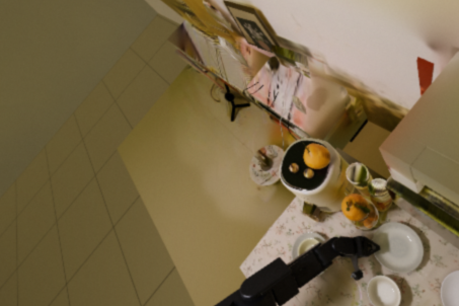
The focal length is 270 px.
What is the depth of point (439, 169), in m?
0.554
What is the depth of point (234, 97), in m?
2.217
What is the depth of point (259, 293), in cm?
82.3
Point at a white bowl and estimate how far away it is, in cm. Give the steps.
Pixel: (381, 294)
Edges: (373, 304), (395, 282)
Apparent size = sqrt((395 - 373)^2 + (304 - 282)^2) = 31 px
Physical size ≈ 10.7 cm
Distance = focal length * physical size / apparent size = 270 * 10.7 / 31 = 93.2 cm
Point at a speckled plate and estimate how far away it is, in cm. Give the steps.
Pixel: (402, 244)
Edges: (381, 264), (414, 231)
Apparent size = sqrt((414 - 381)^2 + (264 - 231)^2) = 47 px
Physical size ≈ 16.9 cm
Distance = focal length * physical size / apparent size = 270 * 16.9 / 47 = 97.1 cm
